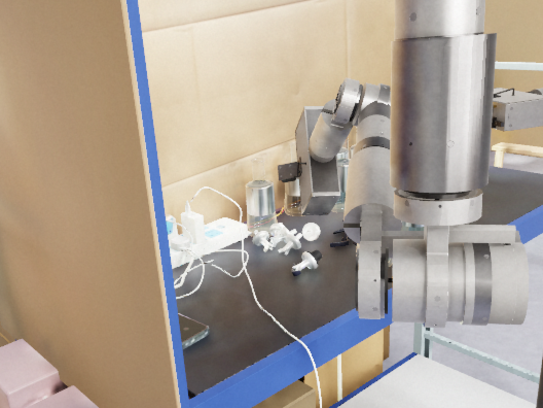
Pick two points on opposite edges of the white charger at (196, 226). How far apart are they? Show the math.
Physical size ≈ 7.1 cm
Endpoints: (185, 209), (205, 240)
Apparent size = √((205 - 185)² + (240 - 209)²) = 37 px
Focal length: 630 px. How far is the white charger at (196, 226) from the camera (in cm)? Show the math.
Distance from the camera = focal length · physical size / apparent size = 630 · 7.1 / 37 = 120.9 cm
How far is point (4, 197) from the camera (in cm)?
87.6
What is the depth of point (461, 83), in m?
0.497
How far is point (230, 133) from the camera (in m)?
1.274
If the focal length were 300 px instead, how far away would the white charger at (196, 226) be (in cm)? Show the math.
Distance from the camera = focal length · physical size / apparent size = 300 · 7.1 / 37 = 57.6 cm
